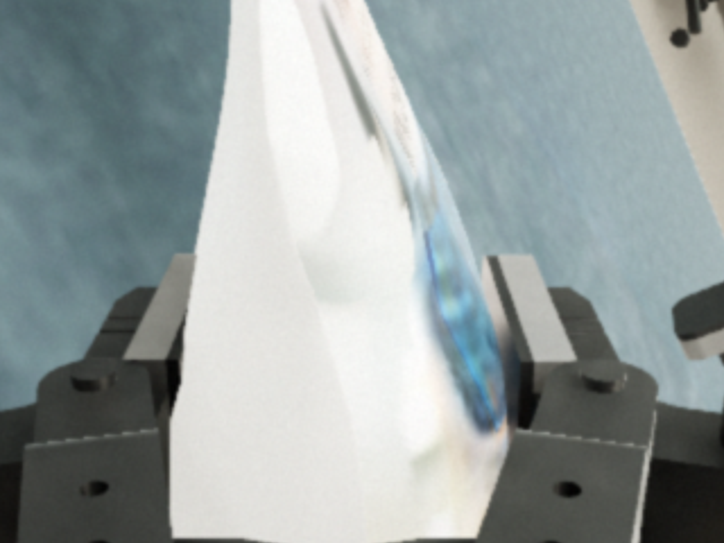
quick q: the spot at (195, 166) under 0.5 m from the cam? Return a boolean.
True

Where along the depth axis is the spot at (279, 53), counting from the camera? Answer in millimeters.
Approximately 93 mm

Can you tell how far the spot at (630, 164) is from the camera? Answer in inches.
Approximately 26.6 in

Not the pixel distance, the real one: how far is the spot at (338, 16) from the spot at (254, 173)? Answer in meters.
Approximately 0.026 m

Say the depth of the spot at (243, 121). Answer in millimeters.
Approximately 99 mm

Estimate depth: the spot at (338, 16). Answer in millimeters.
Approximately 117 mm

